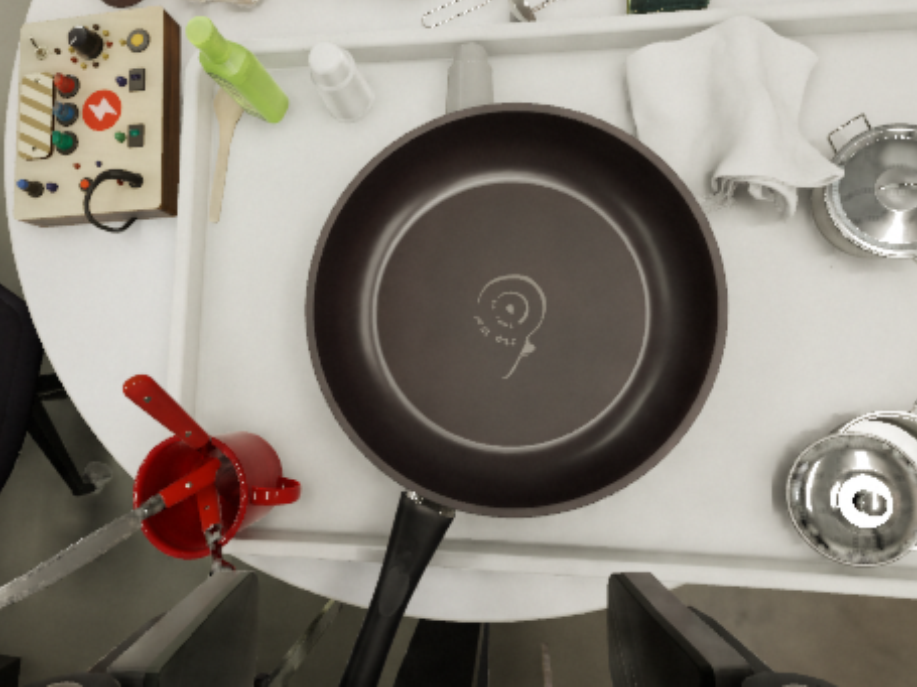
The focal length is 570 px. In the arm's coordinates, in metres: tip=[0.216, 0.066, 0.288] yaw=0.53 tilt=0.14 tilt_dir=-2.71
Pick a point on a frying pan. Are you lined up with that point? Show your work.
Frying pan: pixel (522, 351)
Spot straight below the gripper: (497, 433)
Gap right in the image ≈ 0.022 m
Gap up in the image ≈ 0.067 m
Image right, in the arm's axes = (cos(yaw), sin(yaw)) = (cos(0.53), sin(0.53)) = (0.863, 0.506)
Image up, in the arm's axes = (-sin(yaw), cos(yaw)) = (-0.506, 0.863)
Move = gap right × image right + gap up × image up = 0.022 × (0.863, 0.506) + 0.067 × (-0.506, 0.863) = (-0.015, 0.069) m
New position = tip + move = (0.216, 0.066) + (-0.015, 0.069) = (0.201, 0.135) m
Distance to move = √((-0.015)² + 0.069²) = 0.071 m
Lined up (within 0.02 m)? 0.071 ≥ 0.02, so no
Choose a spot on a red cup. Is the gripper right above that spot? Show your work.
Red cup: pixel (258, 494)
Spot straight below the gripper: (497, 433)
Gap right in the image ≈ -0.178 m
Gap up in the image ≈ -0.043 m
Image right, in the arm's axes = (cos(yaw), sin(yaw)) = (cos(0.53), sin(0.53)) = (0.863, 0.506)
Image up, in the arm's axes = (-sin(yaw), cos(yaw)) = (-0.506, 0.863)
Move = gap right × image right + gap up × image up = -0.178 × (0.863, 0.506) + (-0.043) × (-0.506, 0.863) = (-0.132, -0.127) m
New position = tip + move = (0.216, 0.066) + (-0.132, -0.127) = (0.084, -0.061) m
Distance to move = √((-0.132)² + (-0.127)²) = 0.183 m
Lined up (within 0.02 m)? 0.183 ≥ 0.02, so no
